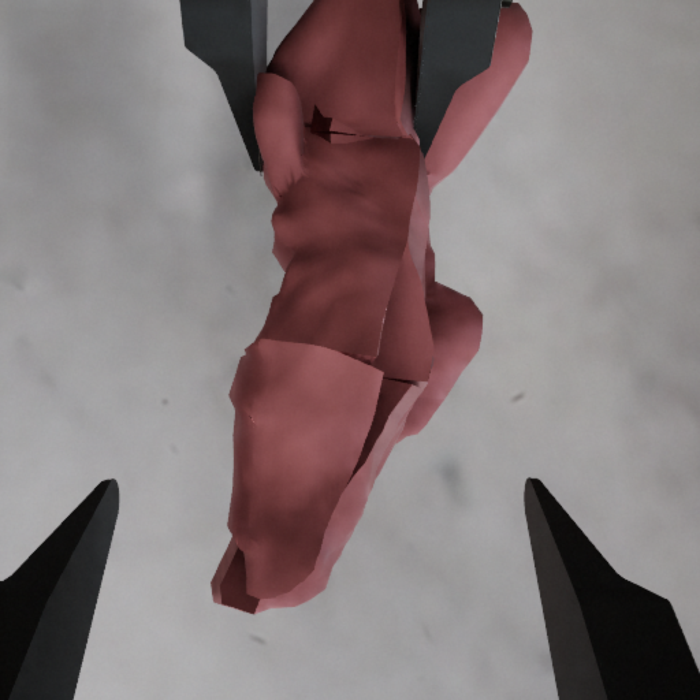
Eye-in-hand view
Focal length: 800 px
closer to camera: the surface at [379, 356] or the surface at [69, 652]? the surface at [69, 652]
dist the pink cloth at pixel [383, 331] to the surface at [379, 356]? Looks like 5 millimetres.
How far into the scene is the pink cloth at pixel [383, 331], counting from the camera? The camera is 151 millimetres from the pink cloth at pixel [383, 331].
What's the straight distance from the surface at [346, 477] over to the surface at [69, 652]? I'd say 53 millimetres.
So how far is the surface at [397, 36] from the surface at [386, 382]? Looks like 67 millimetres.
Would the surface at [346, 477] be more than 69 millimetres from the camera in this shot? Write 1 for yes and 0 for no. 1
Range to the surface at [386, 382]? 149 millimetres, roughly.
